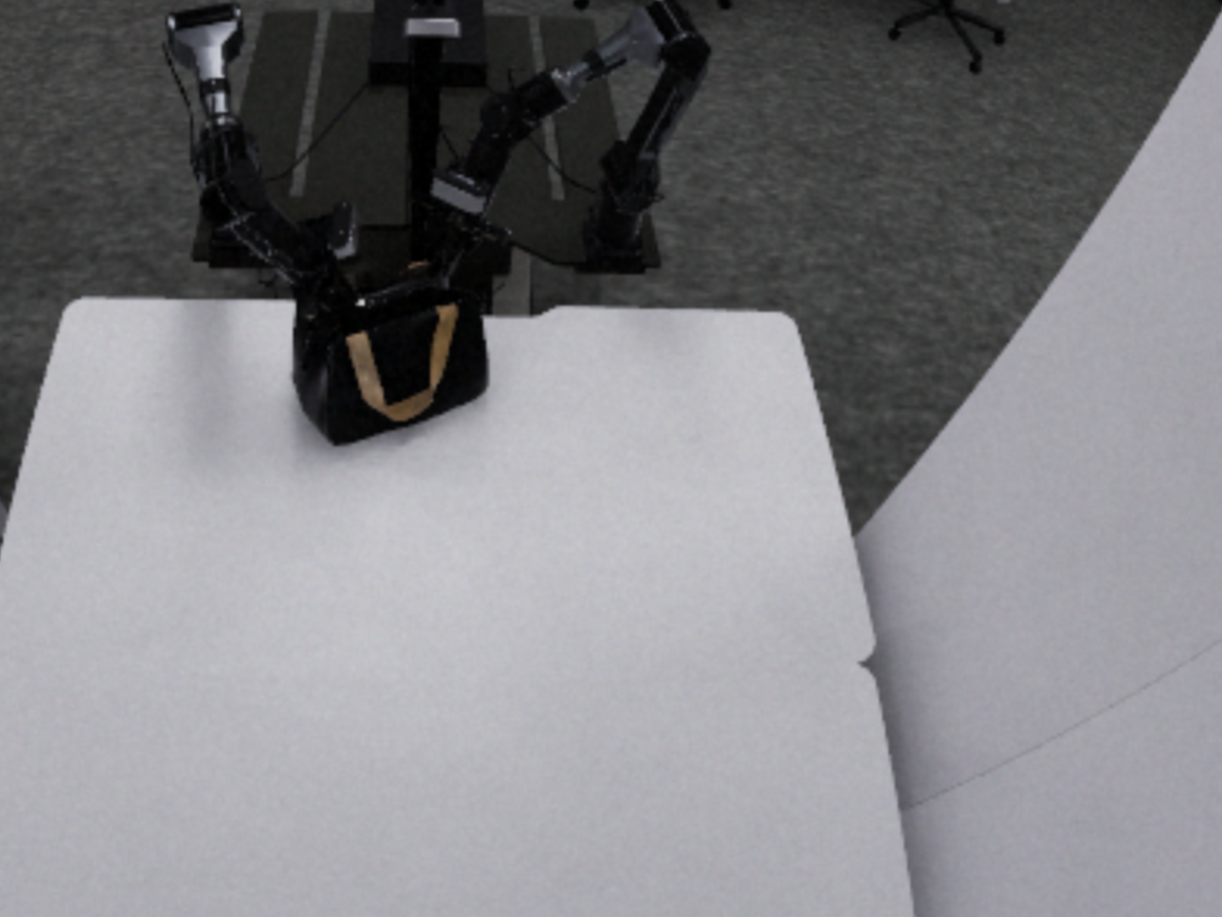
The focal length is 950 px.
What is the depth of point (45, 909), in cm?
87.0
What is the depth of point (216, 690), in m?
1.067
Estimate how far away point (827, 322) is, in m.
2.504
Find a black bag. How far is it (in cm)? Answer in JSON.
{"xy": [425, 357], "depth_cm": 127.9}
